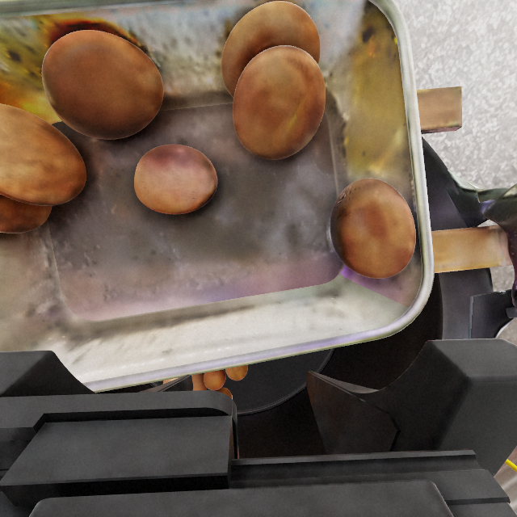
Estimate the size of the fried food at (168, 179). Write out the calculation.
True size ~ 7.1 cm
Edges: (134, 179), (217, 179)
Size in the image = 217 - 134 = 83 px
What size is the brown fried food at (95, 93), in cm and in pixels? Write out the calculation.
True size ~ 8.1 cm
Edges: (77, 131), (123, 38)
Size in the image = sqrt((123 - 77)**2 + (131 - 38)**2) = 104 px
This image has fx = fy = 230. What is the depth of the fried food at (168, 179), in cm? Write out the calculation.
Depth = focal length * true size / size in the image = 230 * 7.1 / 83 = 19.7 cm
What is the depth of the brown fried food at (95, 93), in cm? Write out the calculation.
Depth = focal length * true size / size in the image = 230 * 8.1 / 104 = 17.9 cm
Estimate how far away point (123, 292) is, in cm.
22.5
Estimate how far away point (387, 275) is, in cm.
18.5
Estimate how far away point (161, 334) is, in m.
0.20
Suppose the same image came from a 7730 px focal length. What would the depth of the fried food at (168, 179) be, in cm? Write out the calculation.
Depth = focal length * true size / size in the image = 7730 * 7.1 / 83 = 661.2 cm
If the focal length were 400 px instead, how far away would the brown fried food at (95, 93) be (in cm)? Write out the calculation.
Depth = focal length * true size / size in the image = 400 * 8.1 / 104 = 31.2 cm
